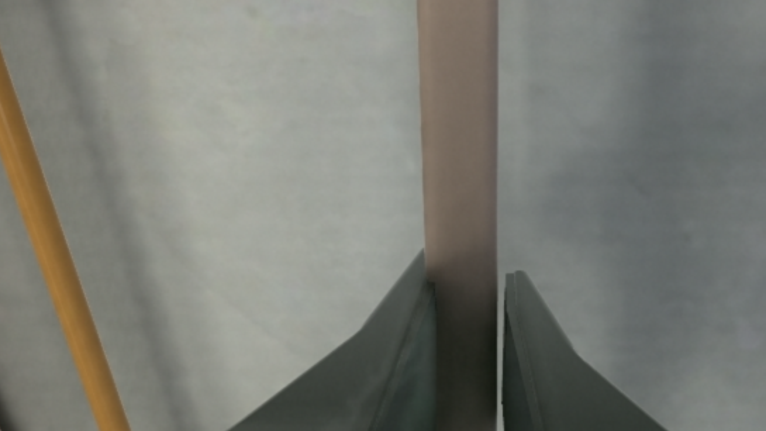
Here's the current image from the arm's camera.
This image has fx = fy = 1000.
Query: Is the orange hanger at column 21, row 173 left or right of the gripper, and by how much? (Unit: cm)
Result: left: 6.6
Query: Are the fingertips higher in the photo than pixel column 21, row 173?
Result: no
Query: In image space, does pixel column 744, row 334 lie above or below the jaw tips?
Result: below
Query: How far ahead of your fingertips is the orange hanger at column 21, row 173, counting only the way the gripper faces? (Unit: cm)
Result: 1.4
